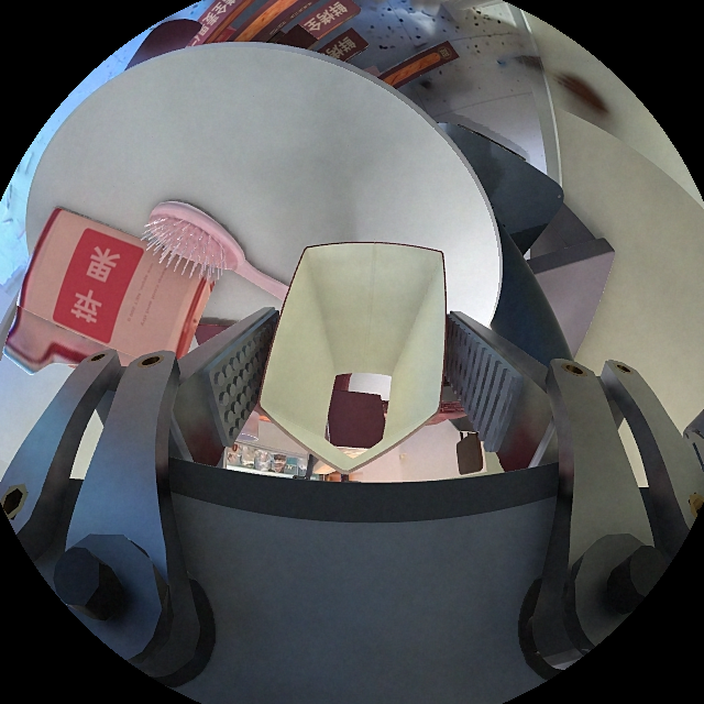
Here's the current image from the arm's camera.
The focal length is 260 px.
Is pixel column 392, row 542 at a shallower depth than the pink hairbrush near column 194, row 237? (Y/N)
Y
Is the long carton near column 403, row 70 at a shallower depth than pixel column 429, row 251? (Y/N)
N
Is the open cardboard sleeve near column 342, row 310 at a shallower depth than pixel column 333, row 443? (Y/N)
Y
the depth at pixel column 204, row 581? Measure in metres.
0.013 metres
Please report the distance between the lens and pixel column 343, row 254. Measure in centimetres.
9.4 centimetres
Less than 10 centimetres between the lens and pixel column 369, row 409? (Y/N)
N
